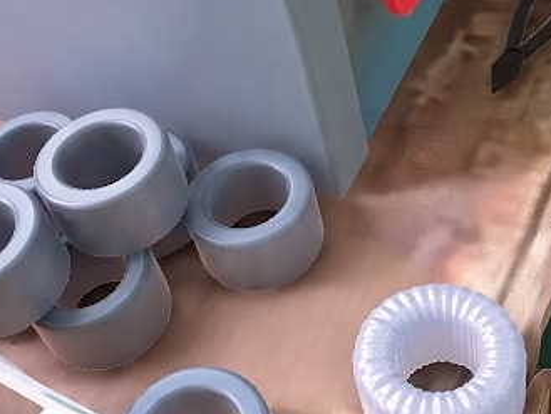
The camera is separated from the white ribbed ring at column 481, row 337 by 0.329 m.
The vector from pixel column 247, row 143 to the white ribbed ring at column 481, row 337 has a length of 0.165 m.
In this image, the depth of pixel column 277, row 248 is roughly 0.392 m.
The z-distance from the camera to pixel column 196, row 24 is 0.389 m.
